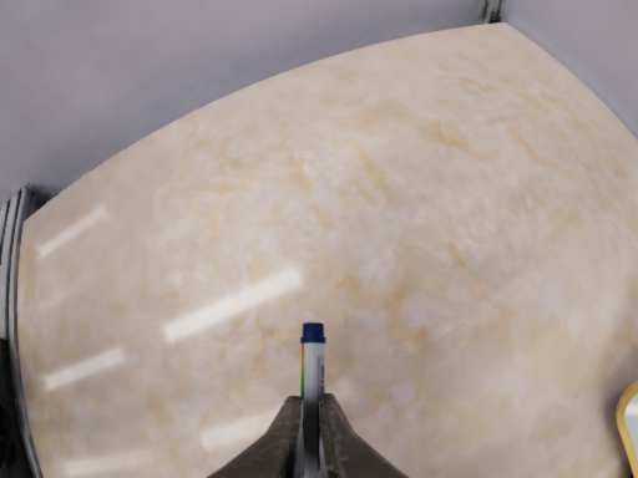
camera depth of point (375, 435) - 15.0 cm.
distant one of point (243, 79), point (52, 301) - Point (243, 79).
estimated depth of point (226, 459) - 15.0 cm.
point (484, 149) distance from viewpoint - 22.3 cm.
